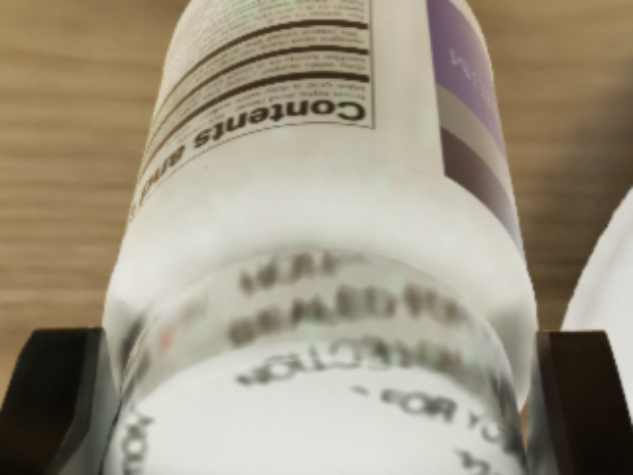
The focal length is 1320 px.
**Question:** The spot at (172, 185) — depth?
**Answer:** 5in

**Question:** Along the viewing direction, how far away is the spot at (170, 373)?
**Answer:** 5in

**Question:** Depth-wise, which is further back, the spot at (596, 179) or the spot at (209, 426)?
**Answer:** the spot at (596, 179)

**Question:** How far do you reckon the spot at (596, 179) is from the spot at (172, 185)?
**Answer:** 5in

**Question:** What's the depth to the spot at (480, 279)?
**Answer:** 5in

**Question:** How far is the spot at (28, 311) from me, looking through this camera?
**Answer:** 10in

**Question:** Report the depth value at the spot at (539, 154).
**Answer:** 9in

